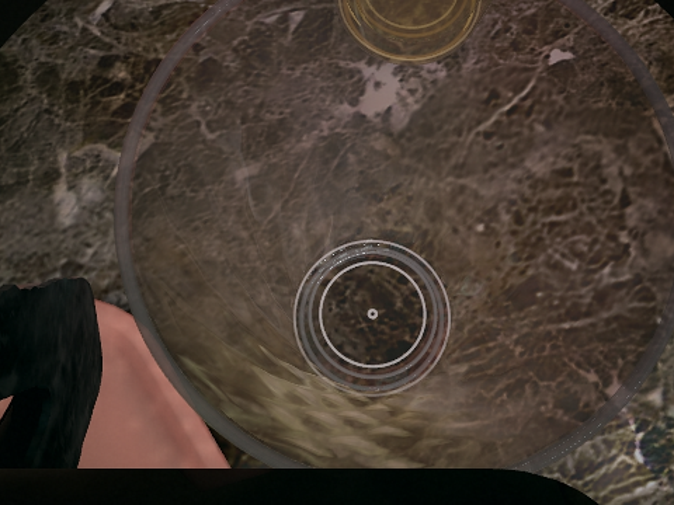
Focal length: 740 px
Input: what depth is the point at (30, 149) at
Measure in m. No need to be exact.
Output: 0.26 m
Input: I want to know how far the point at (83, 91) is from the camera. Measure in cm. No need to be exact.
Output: 26 cm
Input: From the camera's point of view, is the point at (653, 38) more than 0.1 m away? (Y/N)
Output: Y
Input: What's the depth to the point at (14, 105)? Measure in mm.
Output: 262 mm
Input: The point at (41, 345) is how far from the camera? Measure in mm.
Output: 88 mm
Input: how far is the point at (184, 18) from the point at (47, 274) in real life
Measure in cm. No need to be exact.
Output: 10 cm
